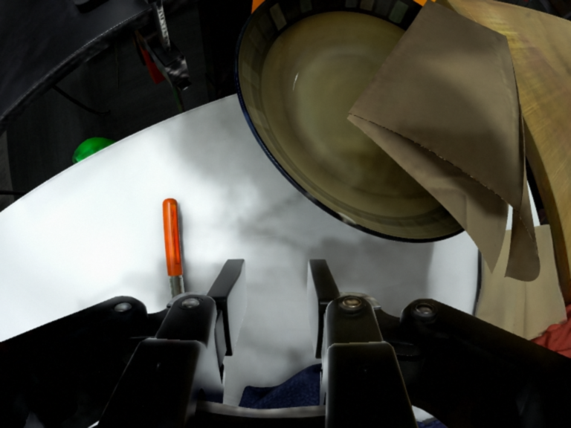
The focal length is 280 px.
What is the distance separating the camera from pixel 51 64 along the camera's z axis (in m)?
0.135

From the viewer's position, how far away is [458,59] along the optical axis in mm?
139

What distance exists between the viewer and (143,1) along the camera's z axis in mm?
153

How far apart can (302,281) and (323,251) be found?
1.23 inches

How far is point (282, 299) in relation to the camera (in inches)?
8.94

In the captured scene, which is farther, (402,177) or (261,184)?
(261,184)

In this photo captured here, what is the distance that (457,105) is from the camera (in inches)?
5.00

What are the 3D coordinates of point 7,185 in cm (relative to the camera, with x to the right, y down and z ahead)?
(-124.1, -12.8, 77.9)

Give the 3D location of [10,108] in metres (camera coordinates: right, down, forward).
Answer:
(-0.215, -0.083, 0.126)

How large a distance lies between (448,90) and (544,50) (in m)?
0.731

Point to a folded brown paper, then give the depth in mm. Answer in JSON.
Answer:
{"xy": [465, 102], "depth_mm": 128}

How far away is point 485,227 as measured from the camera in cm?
14.2

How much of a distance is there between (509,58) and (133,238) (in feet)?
1.119

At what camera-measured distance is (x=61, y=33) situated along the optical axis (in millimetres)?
138

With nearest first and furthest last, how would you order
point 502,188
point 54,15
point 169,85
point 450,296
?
point 502,188 → point 54,15 → point 450,296 → point 169,85

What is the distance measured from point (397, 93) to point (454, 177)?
0.059m

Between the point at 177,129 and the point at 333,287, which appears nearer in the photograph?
the point at 333,287

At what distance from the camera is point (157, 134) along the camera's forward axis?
0.225 metres
